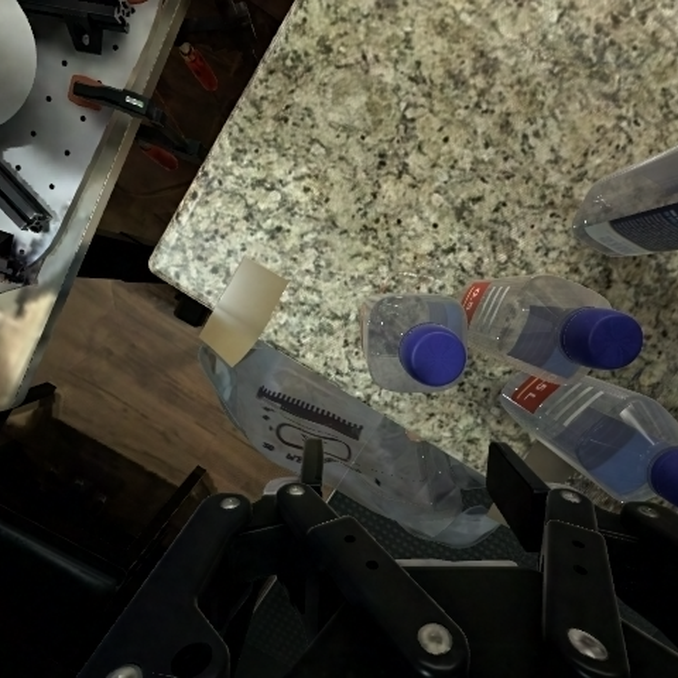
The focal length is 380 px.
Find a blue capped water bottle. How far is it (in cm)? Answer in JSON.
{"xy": [626, 442], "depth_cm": 22.5}
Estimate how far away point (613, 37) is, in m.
0.329
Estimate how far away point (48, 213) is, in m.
0.415
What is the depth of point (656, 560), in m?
0.103
